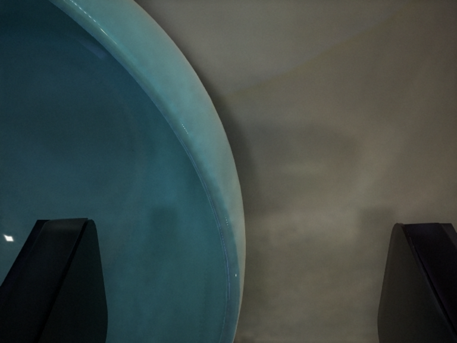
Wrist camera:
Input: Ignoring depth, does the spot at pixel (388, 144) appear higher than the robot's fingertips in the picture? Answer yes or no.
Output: Yes.
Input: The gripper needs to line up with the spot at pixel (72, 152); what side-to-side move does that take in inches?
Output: Left by 1.5 inches.
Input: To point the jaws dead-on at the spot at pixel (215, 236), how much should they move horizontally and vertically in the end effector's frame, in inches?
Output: Left by 0.2 inches and down by 0.5 inches.
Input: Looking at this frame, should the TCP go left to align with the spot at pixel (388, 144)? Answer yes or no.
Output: No.
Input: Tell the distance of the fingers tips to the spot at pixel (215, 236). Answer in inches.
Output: Approx. 1.1 inches.
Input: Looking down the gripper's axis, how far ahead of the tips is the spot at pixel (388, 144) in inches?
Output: Approx. 1.6 inches.
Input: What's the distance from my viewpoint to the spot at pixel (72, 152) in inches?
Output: Approx. 5.0 inches.
